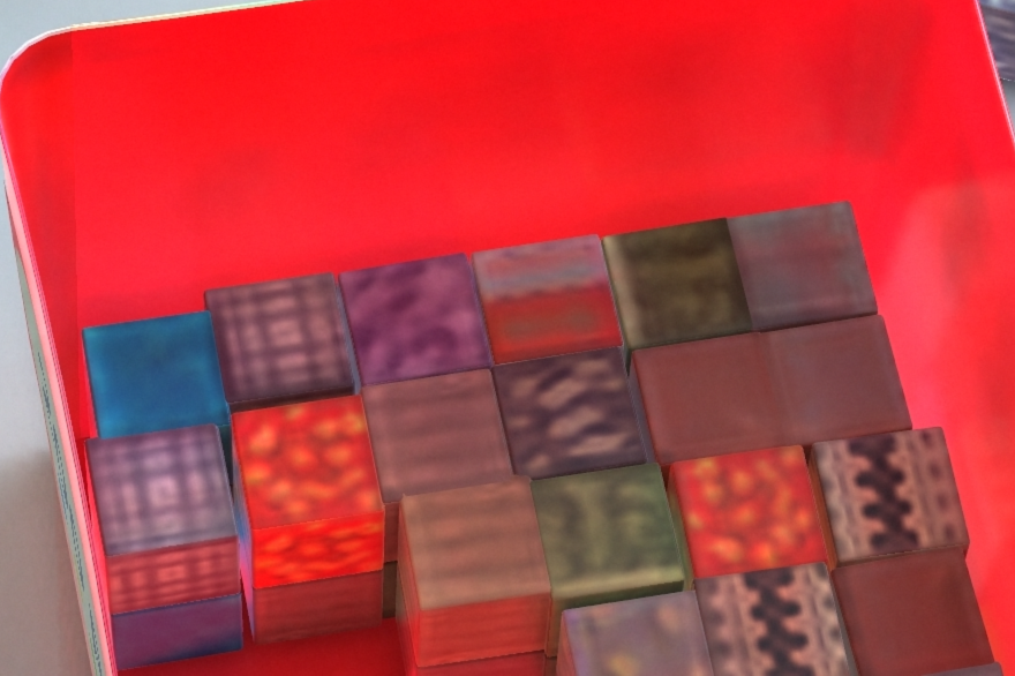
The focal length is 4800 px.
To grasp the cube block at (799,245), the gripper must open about 0.8 inches.
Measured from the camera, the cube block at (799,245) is 29.0 inches away.
